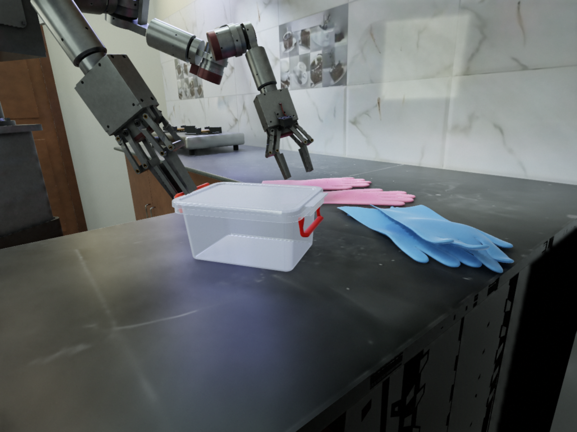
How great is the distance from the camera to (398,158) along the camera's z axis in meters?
1.321

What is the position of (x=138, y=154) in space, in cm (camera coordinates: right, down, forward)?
(-22.6, -9.3, 51.4)

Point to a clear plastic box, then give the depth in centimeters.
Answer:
(258,235), 47.1 centimeters

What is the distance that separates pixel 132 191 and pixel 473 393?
2366mm

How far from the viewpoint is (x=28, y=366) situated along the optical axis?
31.5 cm

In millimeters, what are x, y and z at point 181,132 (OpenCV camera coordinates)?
(-649, -510, 2072)

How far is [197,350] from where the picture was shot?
330 millimetres

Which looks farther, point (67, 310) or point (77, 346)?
point (67, 310)

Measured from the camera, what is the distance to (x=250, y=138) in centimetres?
208.8

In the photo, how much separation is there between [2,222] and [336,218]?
0.710 m

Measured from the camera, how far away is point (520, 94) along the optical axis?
38.20 inches

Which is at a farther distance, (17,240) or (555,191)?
(555,191)

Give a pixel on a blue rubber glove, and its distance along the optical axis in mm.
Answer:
(458, 232), 544 mm

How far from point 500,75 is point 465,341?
2.960 ft

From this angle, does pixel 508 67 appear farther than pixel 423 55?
No

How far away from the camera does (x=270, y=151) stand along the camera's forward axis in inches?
31.74

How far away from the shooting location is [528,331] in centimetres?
62.1

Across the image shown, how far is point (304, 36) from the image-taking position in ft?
5.142

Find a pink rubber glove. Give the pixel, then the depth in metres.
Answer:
(378, 198), 0.818 metres

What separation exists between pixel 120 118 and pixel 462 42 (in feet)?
3.423
